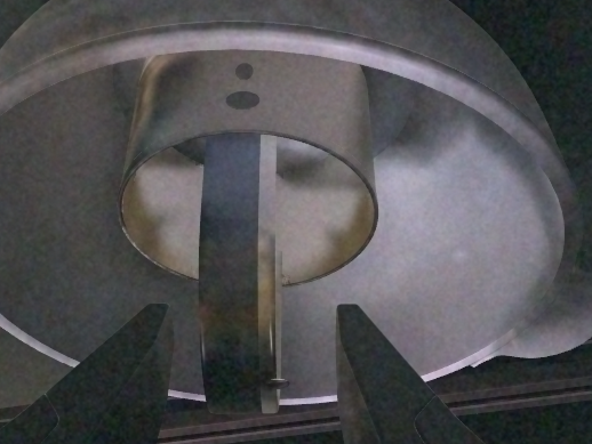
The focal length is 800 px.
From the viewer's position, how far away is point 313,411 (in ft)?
0.95

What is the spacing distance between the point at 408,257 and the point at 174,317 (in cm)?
6.2

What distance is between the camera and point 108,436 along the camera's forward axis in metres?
0.12

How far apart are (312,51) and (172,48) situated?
19 millimetres

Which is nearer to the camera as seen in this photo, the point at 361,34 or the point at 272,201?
the point at 361,34

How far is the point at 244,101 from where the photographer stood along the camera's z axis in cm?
14.9

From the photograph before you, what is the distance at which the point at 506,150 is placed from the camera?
0.17 metres

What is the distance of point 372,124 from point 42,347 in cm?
9.2

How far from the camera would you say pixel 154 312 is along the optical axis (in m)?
0.15

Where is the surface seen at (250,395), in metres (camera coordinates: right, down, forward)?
(-0.008, 0.031, 0.142)

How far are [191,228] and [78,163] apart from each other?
0.03 metres

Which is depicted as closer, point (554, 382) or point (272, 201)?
point (272, 201)

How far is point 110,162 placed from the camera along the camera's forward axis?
0.19 meters

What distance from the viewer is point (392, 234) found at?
20.5 cm

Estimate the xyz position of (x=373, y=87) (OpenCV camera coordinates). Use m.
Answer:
(0.018, -0.031, 0.184)

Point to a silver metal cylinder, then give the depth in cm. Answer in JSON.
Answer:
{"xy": [212, 235], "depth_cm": 13.5}

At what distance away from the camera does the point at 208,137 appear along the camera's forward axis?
0.15 metres

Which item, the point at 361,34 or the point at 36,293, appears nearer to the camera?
the point at 361,34
